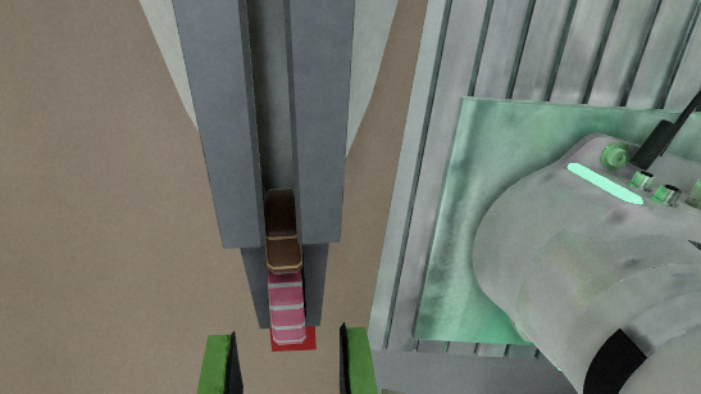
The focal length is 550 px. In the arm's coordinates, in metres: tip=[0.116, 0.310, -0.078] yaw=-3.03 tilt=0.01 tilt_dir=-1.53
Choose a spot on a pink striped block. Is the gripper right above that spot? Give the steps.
Pink striped block: at (292, 315)
Going straight down, the gripper lands at: (288, 327)
Offset right in the picture ≈ 0.002 m
Offset up in the picture ≈ 0.005 m
Picture right, in the arm's axes = (cos(yaw), sin(yaw)) = (cos(-3.03), sin(-3.03)) = (-0.994, -0.111)
Picture up, in the arm's axes = (-sin(yaw), cos(yaw)) = (0.111, -0.994)
Move = offset right × picture right + offset up × picture up = 0.002 × (-0.994, -0.111) + 0.005 × (0.111, -0.994) = (-0.001, -0.005) m
Target = tip + move = (0.116, 0.310) + (-0.001, -0.005) = (0.115, 0.305) m
Distance to move = √((-0.001)² + (-0.005)²) = 0.005 m
Lined up (within 0.02 m)? 0.005 < 0.02, so yes
